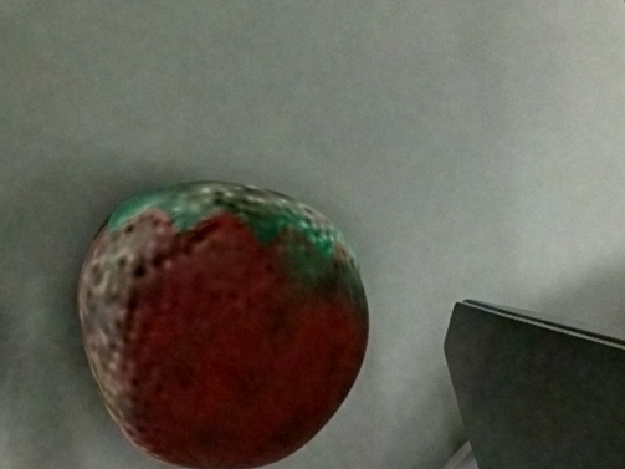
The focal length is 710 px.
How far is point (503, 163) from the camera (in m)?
0.15
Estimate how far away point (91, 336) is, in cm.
10.7
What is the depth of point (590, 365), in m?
0.07
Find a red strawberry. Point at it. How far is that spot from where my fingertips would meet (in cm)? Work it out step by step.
Where the fingertips would meet: at (220, 322), depth: about 11.5 cm
Red strawberry: at (269, 327), depth: about 9.8 cm
Ahead = object depth - fingertip depth = 9.8 - 11.5 = -1.7 cm
Right of the fingertips: about 0.7 cm
Down from the fingertips: about -0.2 cm
Distance = sqrt(ahead^2 + right^2 + down^2) = sqrt((-1.7)^2 + 0.7^2 + (-0.2)^2) = 1.8 cm
